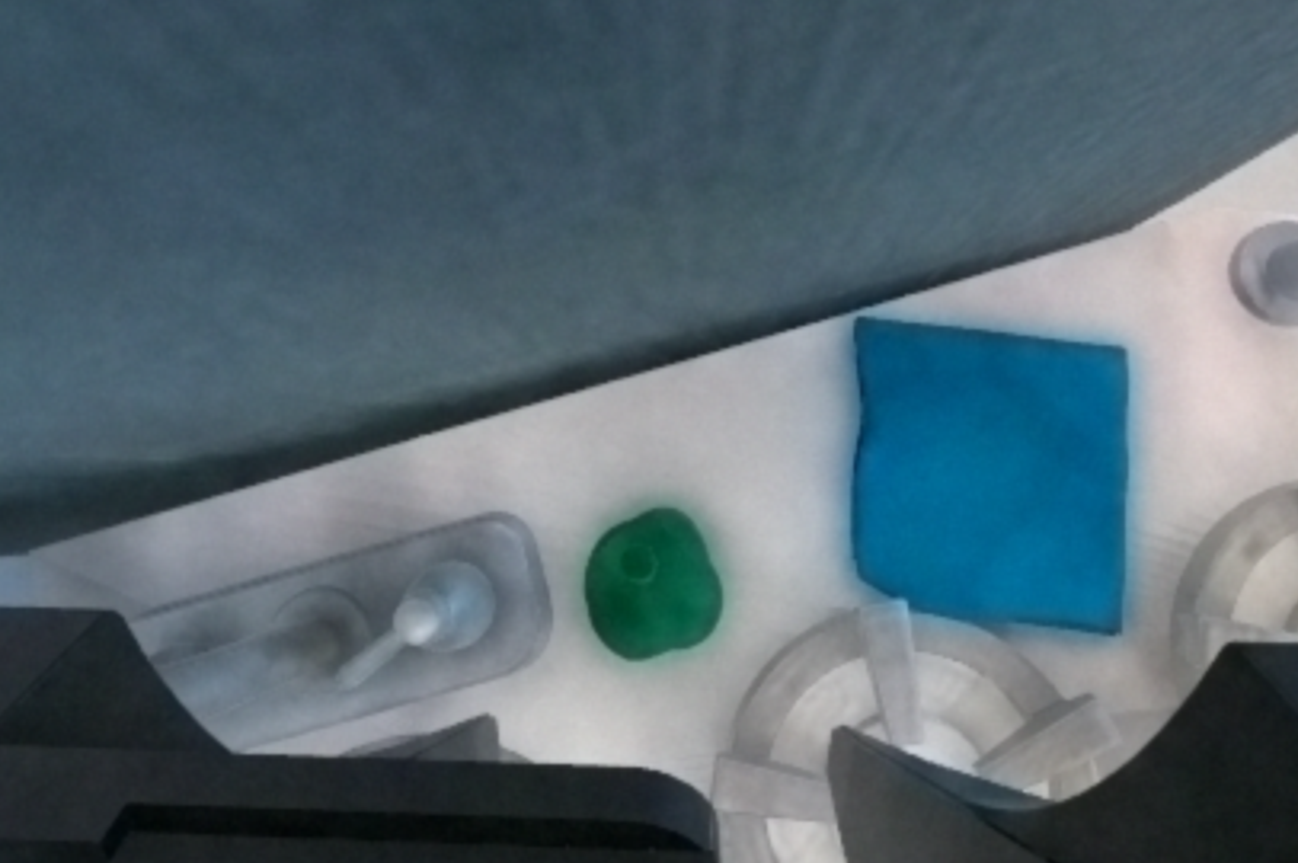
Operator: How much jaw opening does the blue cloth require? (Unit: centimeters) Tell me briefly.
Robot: 10.0 cm wide.
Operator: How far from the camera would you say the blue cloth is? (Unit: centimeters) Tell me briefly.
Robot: Estimated at 29.6 cm.
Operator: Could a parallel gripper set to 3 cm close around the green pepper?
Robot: No
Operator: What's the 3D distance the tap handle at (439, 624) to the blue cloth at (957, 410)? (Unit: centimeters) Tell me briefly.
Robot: About 19.7 cm.
